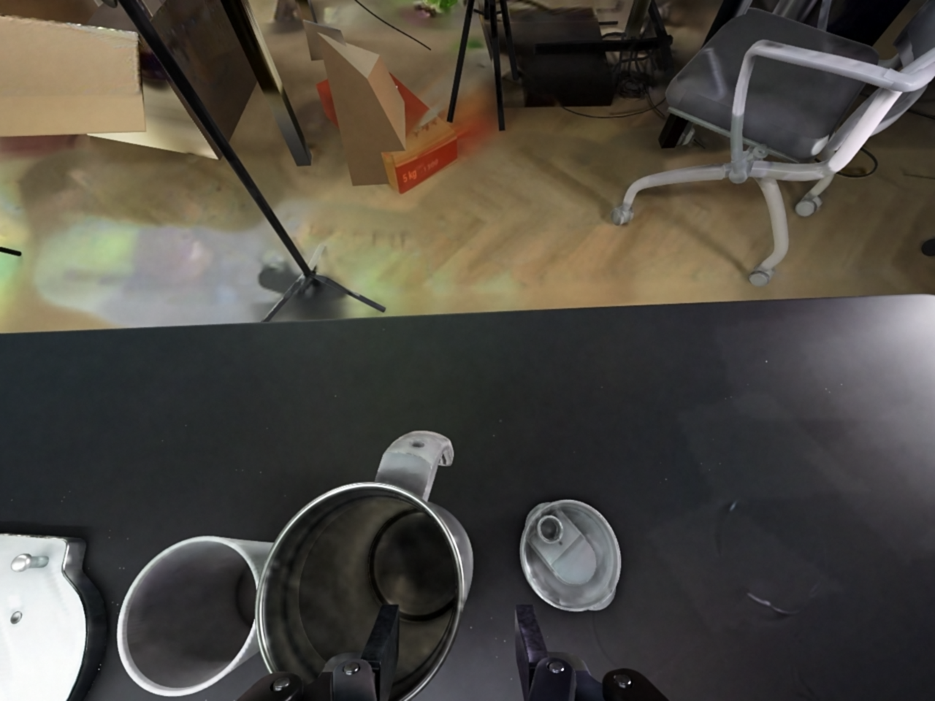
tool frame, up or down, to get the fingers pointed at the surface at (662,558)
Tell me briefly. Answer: Go down.
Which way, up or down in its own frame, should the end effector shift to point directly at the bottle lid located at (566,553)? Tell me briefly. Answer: It's down in the gripper's frame.
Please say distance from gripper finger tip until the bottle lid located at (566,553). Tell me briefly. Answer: Close to 231mm.
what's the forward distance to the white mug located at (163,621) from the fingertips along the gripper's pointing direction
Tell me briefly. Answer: The white mug located at (163,621) is 118mm ahead.
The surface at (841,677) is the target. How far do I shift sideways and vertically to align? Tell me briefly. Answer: Roughly 309mm to the right and 138mm down.
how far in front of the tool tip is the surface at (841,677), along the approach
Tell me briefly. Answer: 186mm more.
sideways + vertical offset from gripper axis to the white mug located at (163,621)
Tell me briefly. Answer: You'd move 200mm to the left and 60mm down.
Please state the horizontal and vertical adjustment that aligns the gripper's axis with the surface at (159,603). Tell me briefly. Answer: Move 202mm to the left and 47mm down.
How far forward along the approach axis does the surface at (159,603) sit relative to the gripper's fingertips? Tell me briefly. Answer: Looks like 117mm.
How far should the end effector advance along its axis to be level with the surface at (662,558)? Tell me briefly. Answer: 215mm.
